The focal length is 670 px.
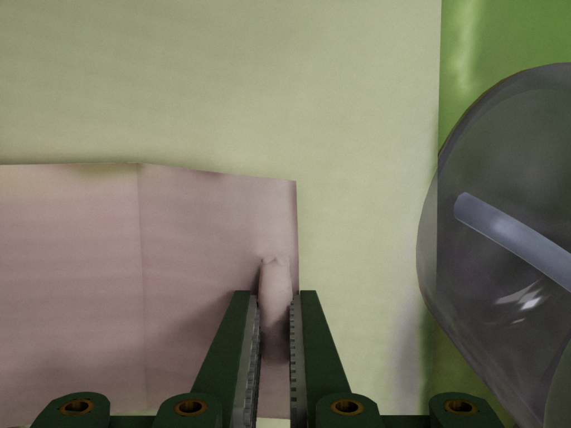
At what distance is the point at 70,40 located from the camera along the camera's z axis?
0.599 ft

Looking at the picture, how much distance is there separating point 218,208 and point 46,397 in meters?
0.092

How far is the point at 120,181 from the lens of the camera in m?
0.192

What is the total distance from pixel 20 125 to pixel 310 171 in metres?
0.090

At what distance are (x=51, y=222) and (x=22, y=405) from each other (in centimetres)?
7.0

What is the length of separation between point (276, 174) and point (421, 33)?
64mm

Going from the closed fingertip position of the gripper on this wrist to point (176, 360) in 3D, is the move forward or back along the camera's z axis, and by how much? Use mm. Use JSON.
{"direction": "forward", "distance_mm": 22}

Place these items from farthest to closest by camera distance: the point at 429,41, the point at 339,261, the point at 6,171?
the point at 339,261 > the point at 429,41 > the point at 6,171

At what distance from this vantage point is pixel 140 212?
19.7 cm

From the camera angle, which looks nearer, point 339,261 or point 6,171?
point 6,171

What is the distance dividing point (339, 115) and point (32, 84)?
0.092 meters

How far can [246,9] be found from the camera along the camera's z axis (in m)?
0.192

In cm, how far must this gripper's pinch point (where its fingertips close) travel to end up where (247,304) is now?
1.6

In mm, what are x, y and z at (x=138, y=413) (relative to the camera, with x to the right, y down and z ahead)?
(-54, 73, 245)

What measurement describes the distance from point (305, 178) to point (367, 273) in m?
0.047

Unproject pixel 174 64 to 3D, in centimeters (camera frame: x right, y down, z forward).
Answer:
(-3.2, -4.3, 19.3)

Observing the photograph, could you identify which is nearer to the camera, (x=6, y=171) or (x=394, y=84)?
(x=6, y=171)

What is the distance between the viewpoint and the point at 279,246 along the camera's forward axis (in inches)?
7.48

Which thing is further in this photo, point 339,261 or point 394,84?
point 339,261

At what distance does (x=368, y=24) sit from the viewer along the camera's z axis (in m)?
0.203

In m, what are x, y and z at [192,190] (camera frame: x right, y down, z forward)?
(-0.027, -0.007, 0.190)

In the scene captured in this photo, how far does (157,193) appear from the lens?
0.193 metres

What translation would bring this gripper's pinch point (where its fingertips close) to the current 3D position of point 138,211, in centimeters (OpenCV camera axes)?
(-4.1, -3.5, 0.4)

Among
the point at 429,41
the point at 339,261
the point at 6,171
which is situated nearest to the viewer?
the point at 6,171

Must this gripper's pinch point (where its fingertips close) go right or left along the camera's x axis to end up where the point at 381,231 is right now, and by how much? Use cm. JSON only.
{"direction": "right", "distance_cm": 3.7}

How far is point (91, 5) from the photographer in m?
0.180

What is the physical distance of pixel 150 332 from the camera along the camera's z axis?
214 millimetres
